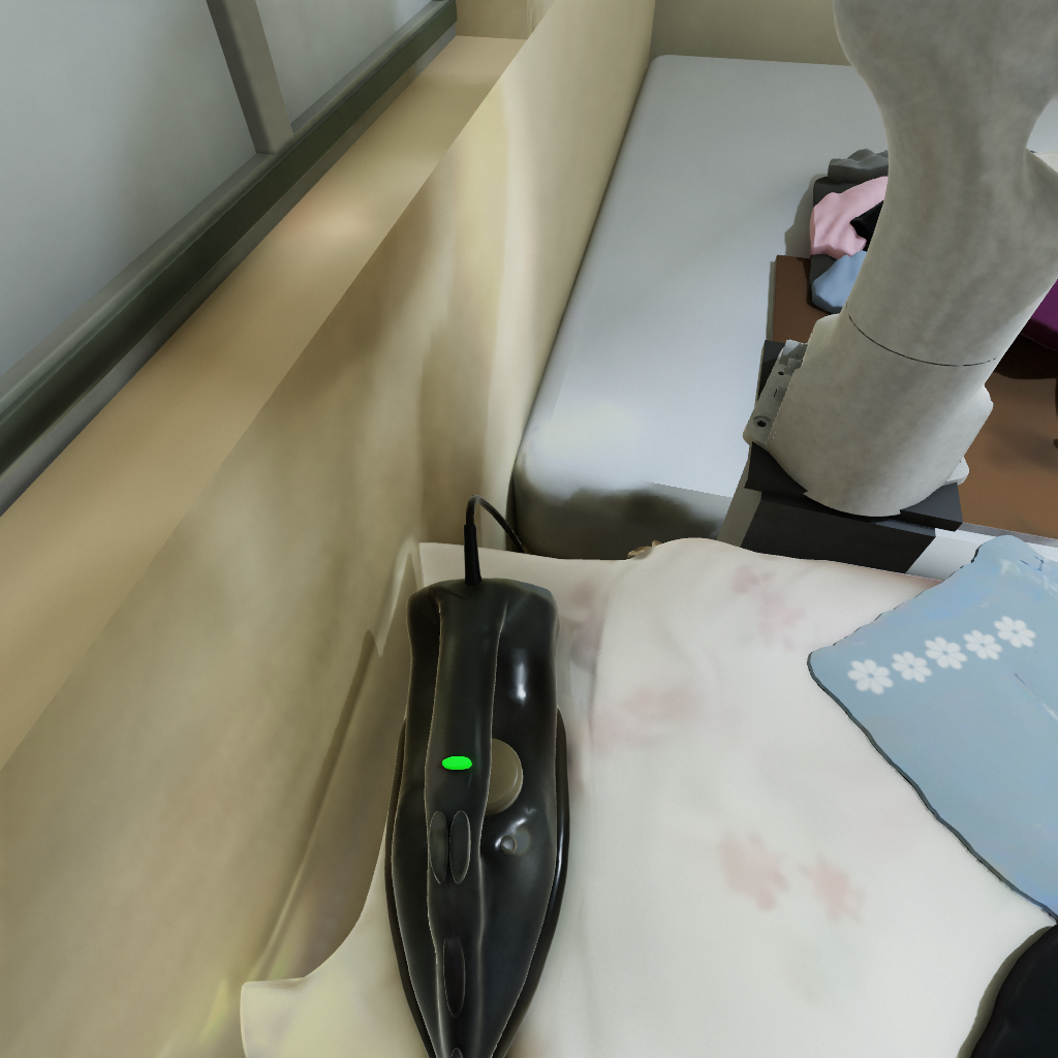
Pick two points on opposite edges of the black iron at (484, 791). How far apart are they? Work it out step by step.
Physical span ≈ 11.6 cm
Endpoints: (391, 788), (569, 795)
Apparent span = √((569 − 391)² + (795 − 788)²) = 178 px
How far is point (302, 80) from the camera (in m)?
0.428
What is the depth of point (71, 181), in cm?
27.9
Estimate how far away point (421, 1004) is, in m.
0.329
